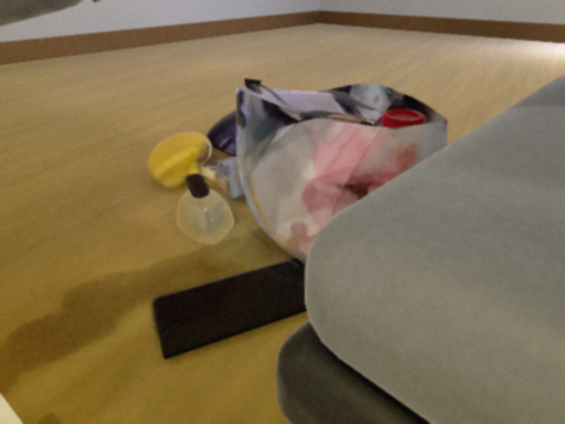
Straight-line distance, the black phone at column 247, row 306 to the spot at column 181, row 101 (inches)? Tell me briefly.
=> About 32.5 inches, straight-line.
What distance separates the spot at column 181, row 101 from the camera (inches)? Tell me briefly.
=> Maybe 42.4 inches.
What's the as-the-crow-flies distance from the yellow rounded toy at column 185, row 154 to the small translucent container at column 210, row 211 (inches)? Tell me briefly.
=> Close to 7.1 inches.
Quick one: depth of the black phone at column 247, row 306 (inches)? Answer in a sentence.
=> That's 15.5 inches.
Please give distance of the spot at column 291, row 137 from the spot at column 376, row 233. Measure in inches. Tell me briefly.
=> Roughly 7.6 inches in a straight line.
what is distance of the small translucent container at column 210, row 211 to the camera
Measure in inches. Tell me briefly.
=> Estimated at 19.3 inches.
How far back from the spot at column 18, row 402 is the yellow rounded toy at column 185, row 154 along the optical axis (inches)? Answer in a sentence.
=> The gap is 12.4 inches.
